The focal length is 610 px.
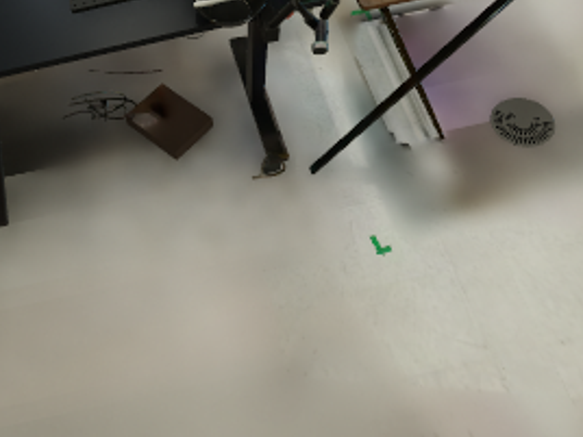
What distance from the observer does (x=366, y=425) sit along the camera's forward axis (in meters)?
1.812

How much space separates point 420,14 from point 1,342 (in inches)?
80.26

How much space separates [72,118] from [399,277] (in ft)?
4.383

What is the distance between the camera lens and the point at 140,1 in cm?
155.8

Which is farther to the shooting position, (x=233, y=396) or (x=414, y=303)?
(x=414, y=303)

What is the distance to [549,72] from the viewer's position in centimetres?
251.1

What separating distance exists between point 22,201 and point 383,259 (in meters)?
1.278

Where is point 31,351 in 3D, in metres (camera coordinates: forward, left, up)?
(1.828, 0.829, -0.423)

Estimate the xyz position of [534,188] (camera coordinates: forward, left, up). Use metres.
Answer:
(2.255, -0.799, 0.096)

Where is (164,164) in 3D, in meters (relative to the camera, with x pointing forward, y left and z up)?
(2.209, 0.469, 0.200)

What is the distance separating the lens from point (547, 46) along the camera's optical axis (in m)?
2.575

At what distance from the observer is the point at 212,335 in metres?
1.904

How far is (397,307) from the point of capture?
200.1 cm

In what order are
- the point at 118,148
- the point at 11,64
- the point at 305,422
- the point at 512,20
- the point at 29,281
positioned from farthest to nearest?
the point at 512,20 > the point at 118,148 > the point at 29,281 > the point at 305,422 > the point at 11,64

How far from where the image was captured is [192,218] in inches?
82.93

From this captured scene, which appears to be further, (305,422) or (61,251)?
(61,251)

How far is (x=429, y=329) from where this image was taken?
1.974m

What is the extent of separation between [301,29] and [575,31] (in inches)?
40.77

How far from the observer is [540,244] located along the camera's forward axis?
2148mm

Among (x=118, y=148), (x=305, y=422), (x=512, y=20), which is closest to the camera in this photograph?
(x=305, y=422)

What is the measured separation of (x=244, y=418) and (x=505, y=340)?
82.8cm

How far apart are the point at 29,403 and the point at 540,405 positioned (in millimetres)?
1514

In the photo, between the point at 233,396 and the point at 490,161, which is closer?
the point at 233,396
